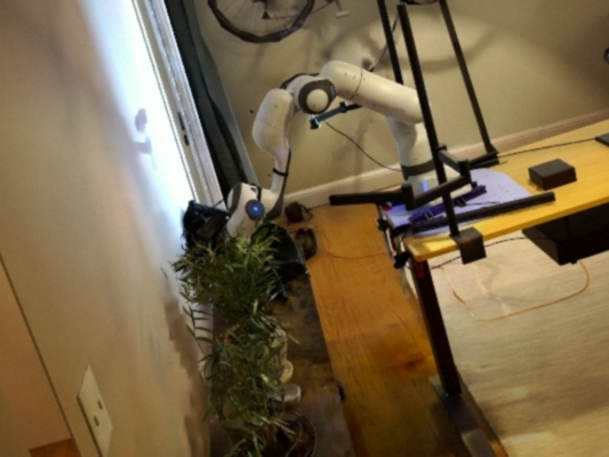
> Give me the depth of point 362,437.
3.47m
> As seen in the photo, which lies farther from the camera: point 121,291 or point 526,232?
point 526,232
> Find the distance between point 102,198 and the camera.
1.87m
> How far does point 397,277 lie from the point of view of this shot?
4.77m
> Estimate how far from the lens point 134,362 is.
1.76m
> Point 333,287 — depth?
4.85m
